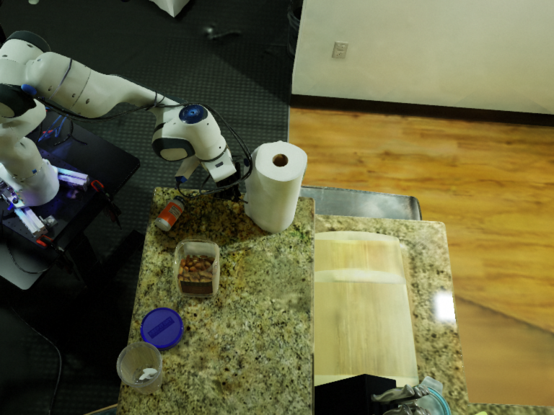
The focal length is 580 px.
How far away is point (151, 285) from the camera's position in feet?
5.319

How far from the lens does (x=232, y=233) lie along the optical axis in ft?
5.644

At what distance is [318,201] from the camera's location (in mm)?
2157

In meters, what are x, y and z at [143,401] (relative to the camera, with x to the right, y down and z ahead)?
(-0.339, 0.496, 1.467)

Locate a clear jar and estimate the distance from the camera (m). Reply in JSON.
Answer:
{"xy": [195, 251], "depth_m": 1.619}

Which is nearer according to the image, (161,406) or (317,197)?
(161,406)

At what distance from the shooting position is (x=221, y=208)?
176.0 centimetres

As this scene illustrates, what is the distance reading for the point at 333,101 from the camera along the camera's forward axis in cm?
317.6

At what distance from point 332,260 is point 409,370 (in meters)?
0.396

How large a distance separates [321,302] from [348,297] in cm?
8.6

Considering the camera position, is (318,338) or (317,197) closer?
(318,338)

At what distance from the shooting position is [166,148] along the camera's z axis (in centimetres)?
144.8

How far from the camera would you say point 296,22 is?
312.7 centimetres

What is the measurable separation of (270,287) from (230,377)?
0.277 meters

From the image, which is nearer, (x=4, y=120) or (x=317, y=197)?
(x=4, y=120)

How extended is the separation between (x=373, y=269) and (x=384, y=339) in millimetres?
222

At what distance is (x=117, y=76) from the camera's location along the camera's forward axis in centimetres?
143.0

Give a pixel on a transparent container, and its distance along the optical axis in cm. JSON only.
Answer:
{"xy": [128, 368], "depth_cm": 142.8}

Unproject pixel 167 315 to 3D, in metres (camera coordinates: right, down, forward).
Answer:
(-0.296, 0.294, 1.557)
